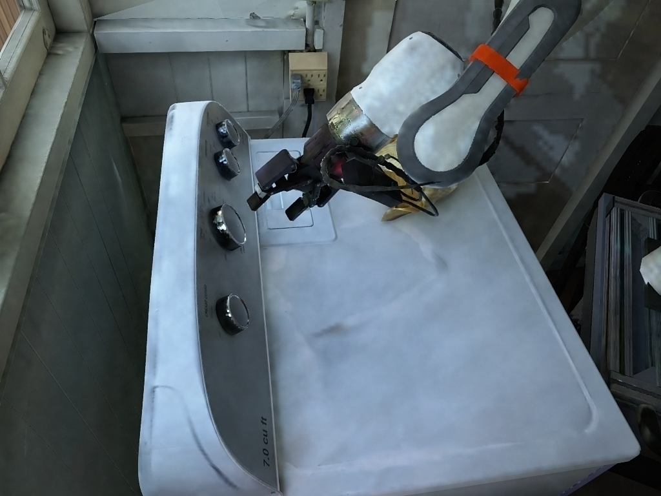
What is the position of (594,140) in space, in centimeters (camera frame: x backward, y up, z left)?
(-155.1, 33.4, -82.2)

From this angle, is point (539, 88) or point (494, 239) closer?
point (494, 239)

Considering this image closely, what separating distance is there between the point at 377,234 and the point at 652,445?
1.818 ft

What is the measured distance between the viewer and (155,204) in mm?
1418

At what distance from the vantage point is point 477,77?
21.64 inches

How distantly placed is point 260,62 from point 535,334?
2.721ft

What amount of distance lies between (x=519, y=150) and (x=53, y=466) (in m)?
1.418

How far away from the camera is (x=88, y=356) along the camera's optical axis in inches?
33.16

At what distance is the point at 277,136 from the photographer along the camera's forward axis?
132.1 centimetres

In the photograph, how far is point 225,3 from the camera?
103.6 cm

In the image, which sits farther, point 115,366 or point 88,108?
point 115,366

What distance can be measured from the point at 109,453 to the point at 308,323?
0.481m

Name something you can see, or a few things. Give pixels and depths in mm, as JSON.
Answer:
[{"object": "dryer knob", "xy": [227, 135], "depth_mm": 885}, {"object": "dryer timer dial", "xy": [233, 237], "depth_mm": 725}]

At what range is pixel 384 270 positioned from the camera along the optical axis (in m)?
0.872

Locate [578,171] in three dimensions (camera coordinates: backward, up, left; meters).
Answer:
(-1.648, 0.253, -0.818)

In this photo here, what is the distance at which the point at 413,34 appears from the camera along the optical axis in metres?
0.639

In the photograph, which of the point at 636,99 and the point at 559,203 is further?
the point at 559,203

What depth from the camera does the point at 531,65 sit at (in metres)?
0.542
